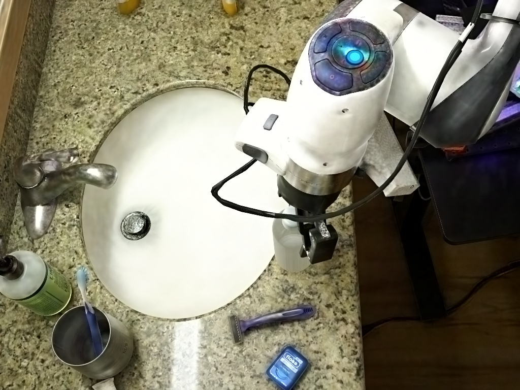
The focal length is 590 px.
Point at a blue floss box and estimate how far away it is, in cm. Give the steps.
Pixel: (289, 367)
Edge pixels: (276, 382), (300, 353)
Apparent size = √((300 - 276)² + (382 - 353)²) = 38 px
Real size ≈ 5.2 cm
Distance = focal length · real size / apparent size = 590 · 5.2 / 38 = 80.7 cm
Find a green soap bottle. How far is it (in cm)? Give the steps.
Pixel: (30, 288)
Edge pixels: (22, 305), (47, 262)
Apparent size = √((47 - 22)² + (305 - 262)²) = 50 px
Real size ≈ 6.8 cm
Distance = focal length · real size / apparent size = 590 · 6.8 / 50 = 80.2 cm
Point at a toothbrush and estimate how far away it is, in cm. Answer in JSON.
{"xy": [95, 335], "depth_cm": 79.9}
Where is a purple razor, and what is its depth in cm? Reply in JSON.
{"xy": [300, 313], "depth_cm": 84.7}
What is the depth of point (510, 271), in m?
1.72
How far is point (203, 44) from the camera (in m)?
1.08
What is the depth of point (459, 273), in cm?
172.8
